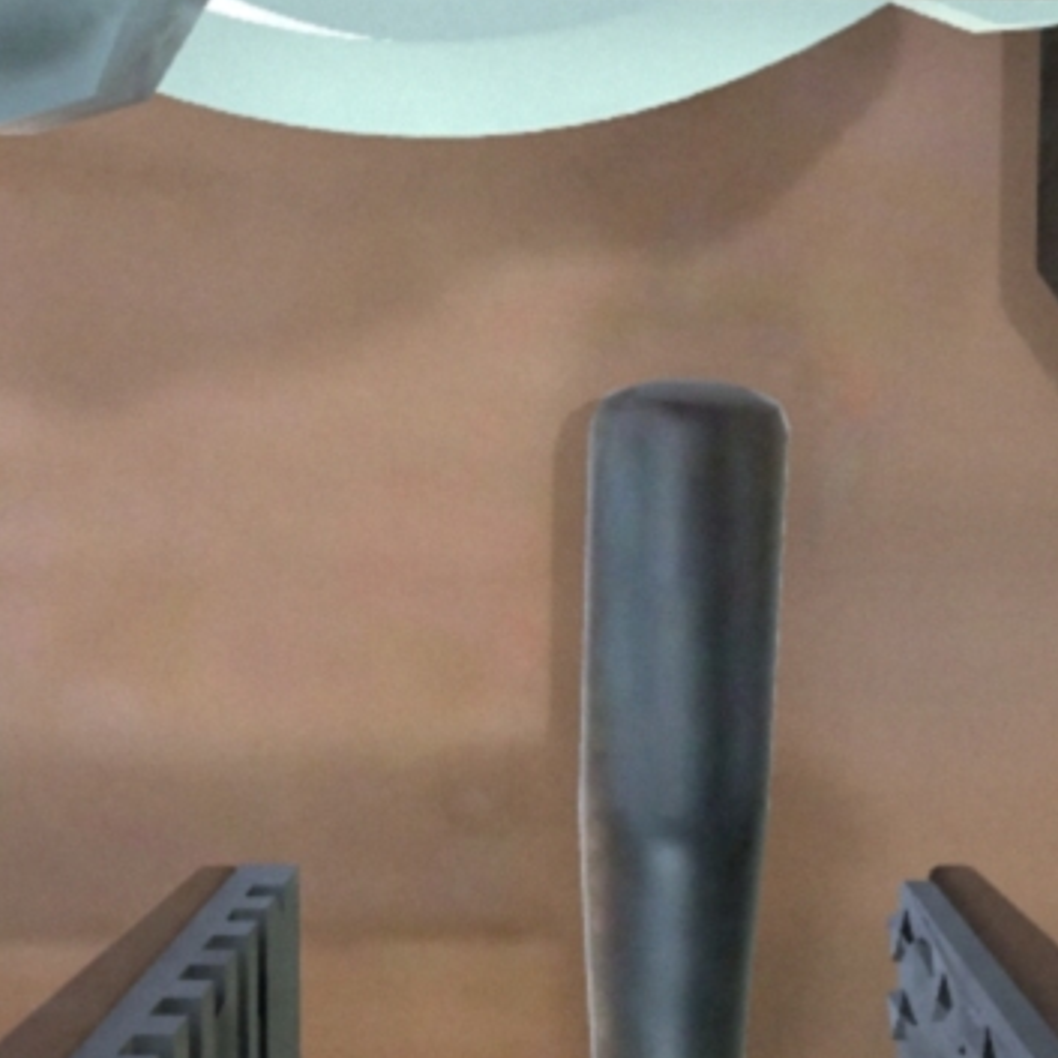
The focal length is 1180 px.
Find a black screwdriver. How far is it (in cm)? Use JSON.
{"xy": [696, 543], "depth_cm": 10.0}
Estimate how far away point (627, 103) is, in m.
0.07
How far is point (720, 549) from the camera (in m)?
0.10
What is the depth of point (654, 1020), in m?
0.12
